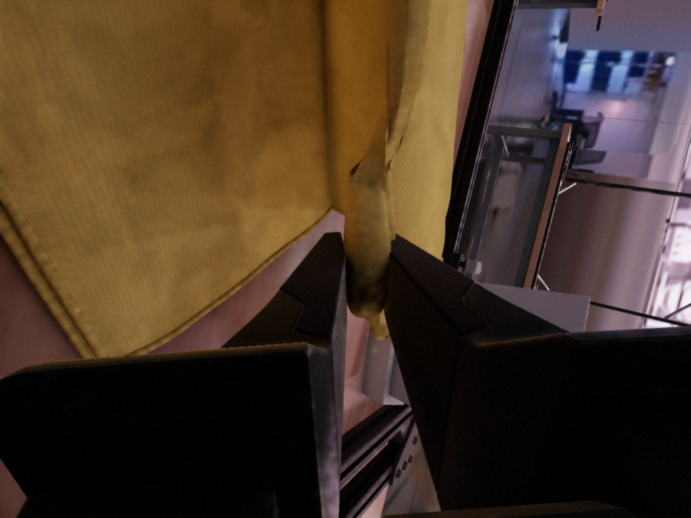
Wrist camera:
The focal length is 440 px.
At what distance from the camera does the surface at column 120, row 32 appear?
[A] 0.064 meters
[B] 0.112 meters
B
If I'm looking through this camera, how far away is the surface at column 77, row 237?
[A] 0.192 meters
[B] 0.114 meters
B
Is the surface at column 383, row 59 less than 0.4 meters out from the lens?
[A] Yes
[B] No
A
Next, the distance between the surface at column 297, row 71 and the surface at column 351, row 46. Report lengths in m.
0.024 meters.
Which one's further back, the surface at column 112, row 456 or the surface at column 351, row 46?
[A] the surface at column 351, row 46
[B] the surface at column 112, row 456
A
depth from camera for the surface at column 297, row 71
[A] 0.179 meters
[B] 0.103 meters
A
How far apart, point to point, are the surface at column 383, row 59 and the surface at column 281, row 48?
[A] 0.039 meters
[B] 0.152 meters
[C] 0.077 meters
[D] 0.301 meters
A
